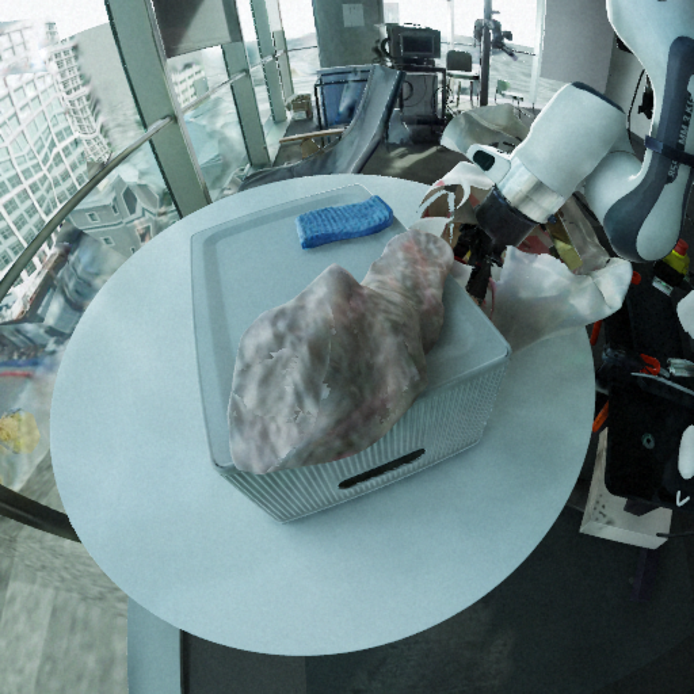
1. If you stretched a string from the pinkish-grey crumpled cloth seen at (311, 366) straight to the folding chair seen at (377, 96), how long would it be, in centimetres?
160.9 centimetres
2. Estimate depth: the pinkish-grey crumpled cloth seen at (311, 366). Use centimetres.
20.4 centimetres
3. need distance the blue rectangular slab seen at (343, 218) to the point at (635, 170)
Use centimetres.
34.8 centimetres
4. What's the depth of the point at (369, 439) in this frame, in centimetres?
23.5 centimetres
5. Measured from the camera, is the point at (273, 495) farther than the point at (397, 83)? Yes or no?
No
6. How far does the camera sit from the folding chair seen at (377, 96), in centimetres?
129.8 centimetres
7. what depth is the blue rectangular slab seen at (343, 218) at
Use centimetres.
39.2 centimetres
